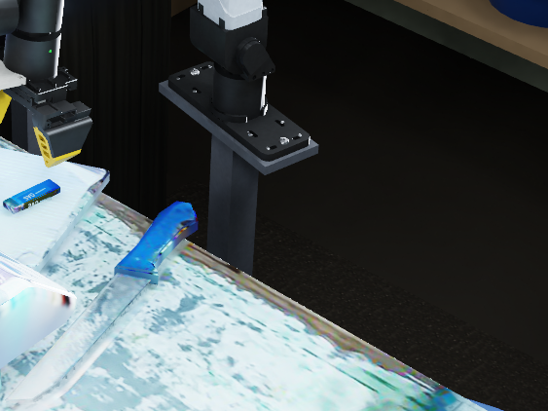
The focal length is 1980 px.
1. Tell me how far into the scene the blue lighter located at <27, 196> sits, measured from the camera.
around 2.20 m
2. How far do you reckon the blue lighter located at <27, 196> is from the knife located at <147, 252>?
around 0.16 m
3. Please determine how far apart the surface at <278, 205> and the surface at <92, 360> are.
around 1.55 m
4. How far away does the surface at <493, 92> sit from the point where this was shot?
around 3.89 m
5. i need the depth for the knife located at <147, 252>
around 2.14 m
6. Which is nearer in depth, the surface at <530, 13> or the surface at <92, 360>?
the surface at <92, 360>
